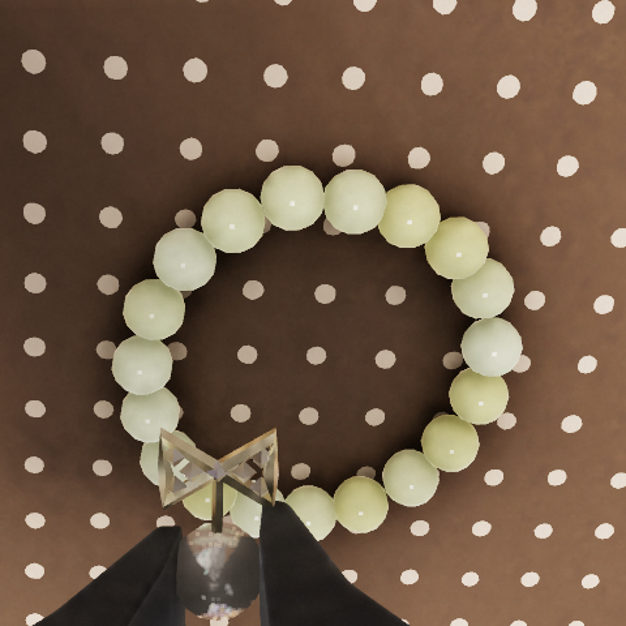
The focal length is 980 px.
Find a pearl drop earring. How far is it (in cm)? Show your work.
Location: (209, 590)
Edges: (217, 460), (217, 620)
Size in the image = 620 − 460 = 160 px
Actual size ≈ 1.8 cm
Depth = focal length × actual size ÷ size in the image = 980 × 1.8 ÷ 160 = 11.0 cm
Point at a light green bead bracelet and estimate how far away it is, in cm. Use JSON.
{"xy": [178, 252], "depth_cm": 15.3}
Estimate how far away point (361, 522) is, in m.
0.175
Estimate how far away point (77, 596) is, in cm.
9.0
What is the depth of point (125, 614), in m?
0.085
